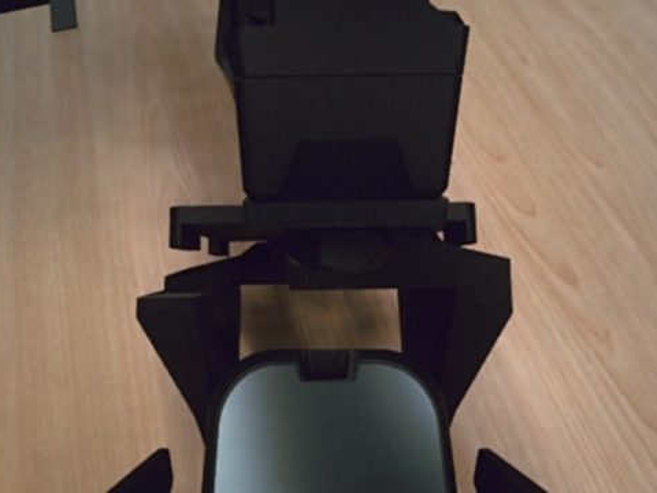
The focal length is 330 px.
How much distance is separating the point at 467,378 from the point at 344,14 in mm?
113

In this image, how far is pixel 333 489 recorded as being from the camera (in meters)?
0.09

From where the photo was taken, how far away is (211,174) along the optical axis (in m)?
0.22

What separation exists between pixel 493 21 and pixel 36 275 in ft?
1.26

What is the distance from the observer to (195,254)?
0.663 feet

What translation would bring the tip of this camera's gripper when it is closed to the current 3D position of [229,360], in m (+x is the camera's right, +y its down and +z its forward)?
(-0.042, -0.017, 0.040)

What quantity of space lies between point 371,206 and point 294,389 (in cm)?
7.8

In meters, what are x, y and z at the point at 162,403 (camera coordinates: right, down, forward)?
(-0.091, 0.085, 0.174)

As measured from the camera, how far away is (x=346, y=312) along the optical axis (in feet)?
0.64

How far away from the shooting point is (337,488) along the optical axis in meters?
0.09

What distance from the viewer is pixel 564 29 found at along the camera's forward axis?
280 millimetres

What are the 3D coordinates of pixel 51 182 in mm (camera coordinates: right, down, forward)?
(-187, -43, 212)

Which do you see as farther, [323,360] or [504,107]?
[504,107]

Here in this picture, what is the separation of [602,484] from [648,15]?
355mm

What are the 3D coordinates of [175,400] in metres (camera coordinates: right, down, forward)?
(-0.083, 0.084, 0.175)

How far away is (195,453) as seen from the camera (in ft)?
0.55

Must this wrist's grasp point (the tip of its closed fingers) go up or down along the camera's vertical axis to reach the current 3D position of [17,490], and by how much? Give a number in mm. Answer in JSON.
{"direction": "down", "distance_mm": 55}

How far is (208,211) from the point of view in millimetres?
103

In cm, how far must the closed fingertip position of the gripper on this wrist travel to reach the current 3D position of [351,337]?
9.1

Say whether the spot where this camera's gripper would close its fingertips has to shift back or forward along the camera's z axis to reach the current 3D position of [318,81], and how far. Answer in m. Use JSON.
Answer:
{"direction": "back", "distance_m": 0.068}

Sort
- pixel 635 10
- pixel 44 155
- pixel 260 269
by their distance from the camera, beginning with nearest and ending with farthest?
pixel 260 269, pixel 44 155, pixel 635 10

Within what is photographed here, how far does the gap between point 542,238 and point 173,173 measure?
246mm

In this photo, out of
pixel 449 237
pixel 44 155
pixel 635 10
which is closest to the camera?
pixel 449 237

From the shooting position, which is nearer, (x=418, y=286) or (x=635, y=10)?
(x=418, y=286)

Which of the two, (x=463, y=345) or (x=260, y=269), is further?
(x=260, y=269)

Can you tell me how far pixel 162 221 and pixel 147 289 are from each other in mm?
45

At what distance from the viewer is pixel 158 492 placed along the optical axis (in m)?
0.09
